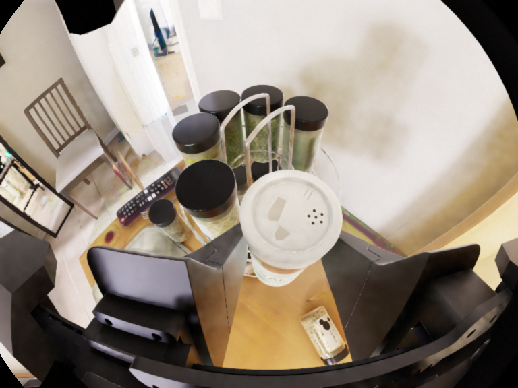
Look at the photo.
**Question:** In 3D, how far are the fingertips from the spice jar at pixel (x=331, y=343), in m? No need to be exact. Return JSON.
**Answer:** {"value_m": 0.24}

